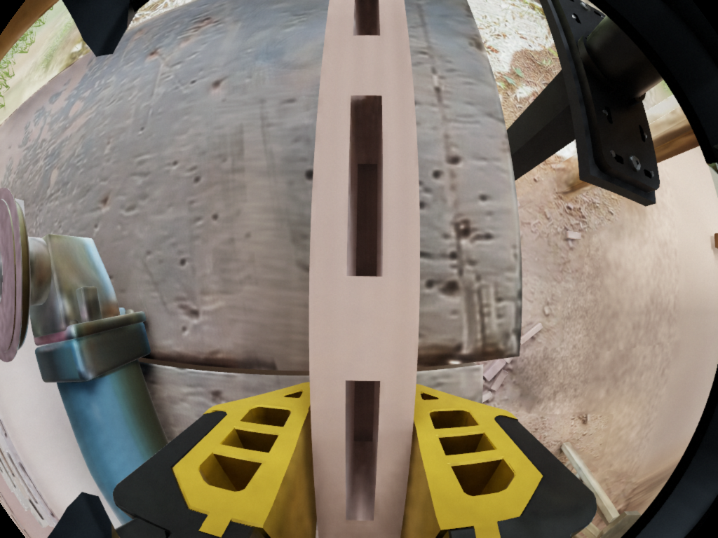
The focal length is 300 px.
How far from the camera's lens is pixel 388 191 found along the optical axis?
61 millimetres

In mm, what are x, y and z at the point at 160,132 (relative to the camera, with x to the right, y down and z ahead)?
(-138, -95, 157)

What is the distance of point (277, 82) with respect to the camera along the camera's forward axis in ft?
0.51

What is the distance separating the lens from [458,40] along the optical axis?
0.15 metres

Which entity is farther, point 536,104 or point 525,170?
point 525,170

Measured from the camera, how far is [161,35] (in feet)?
0.53

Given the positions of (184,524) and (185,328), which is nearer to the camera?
(184,524)

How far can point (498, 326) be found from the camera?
148 mm

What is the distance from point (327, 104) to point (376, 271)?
61mm

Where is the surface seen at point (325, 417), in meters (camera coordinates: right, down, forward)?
(-0.007, 0.033, 0.060)

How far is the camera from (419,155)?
6.00 inches

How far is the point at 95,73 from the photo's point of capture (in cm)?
16.4

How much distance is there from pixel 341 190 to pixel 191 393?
0.533ft

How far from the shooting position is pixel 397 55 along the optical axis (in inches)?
2.46

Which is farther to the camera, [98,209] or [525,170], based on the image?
[525,170]

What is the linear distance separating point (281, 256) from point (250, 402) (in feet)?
0.31
